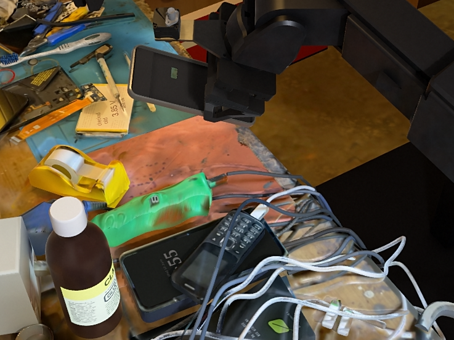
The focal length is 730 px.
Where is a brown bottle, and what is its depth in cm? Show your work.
Pixel: (87, 274)
Endpoints: (55, 289), (115, 273)
Apparent span = sqrt((115 - 55)^2 + (289 - 273)^2) = 62 px
True span: about 5.4 cm
Depth = focal length * true span / apparent span = 730 * 5.4 / 62 = 63.6 cm
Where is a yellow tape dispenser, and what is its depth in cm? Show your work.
Pixel: (68, 161)
Endpoints: (39, 163), (128, 189)
Apparent span = sqrt((128 - 39)^2 + (189 - 163)^2) = 93 px
True span: about 10.6 cm
Depth = focal length * true span / apparent span = 730 * 10.6 / 93 = 83.2 cm
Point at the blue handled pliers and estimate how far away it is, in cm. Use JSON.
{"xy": [58, 37], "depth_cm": 102.8}
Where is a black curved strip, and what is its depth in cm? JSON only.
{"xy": [74, 23], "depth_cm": 104.1}
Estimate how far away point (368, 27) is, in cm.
64.5
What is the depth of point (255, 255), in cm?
75.6
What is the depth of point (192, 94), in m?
0.826
